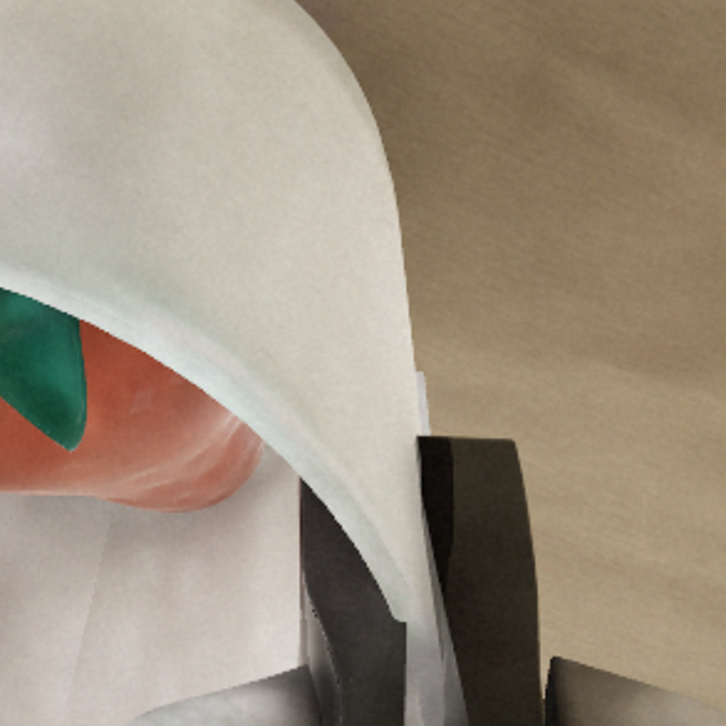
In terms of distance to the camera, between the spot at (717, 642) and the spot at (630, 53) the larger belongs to the spot at (717, 642).
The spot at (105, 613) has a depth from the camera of 18 cm.
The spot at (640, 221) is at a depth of 23 cm.
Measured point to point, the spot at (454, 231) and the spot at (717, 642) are 7 cm apart.
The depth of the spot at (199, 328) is 11 cm.
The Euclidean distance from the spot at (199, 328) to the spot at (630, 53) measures 12 cm.
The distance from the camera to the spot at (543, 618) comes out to 25 cm.
